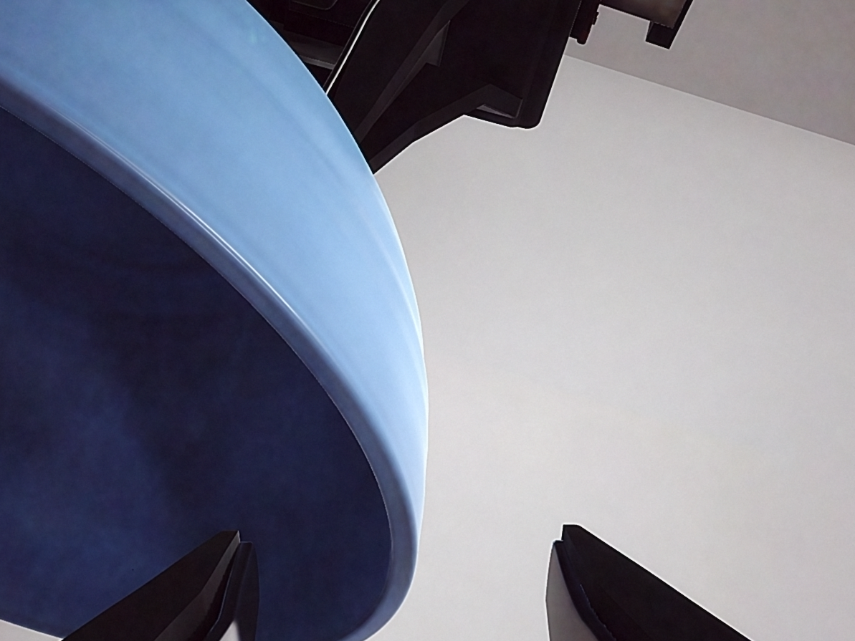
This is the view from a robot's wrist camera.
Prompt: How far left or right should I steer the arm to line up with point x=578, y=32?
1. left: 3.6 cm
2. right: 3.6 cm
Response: 2

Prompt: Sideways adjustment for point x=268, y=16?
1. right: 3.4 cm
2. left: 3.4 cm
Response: 2

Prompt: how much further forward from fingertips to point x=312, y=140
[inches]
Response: 0.7 in

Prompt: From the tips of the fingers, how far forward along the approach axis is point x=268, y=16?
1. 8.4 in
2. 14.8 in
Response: 1

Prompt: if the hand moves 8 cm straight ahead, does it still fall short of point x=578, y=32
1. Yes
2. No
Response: 1

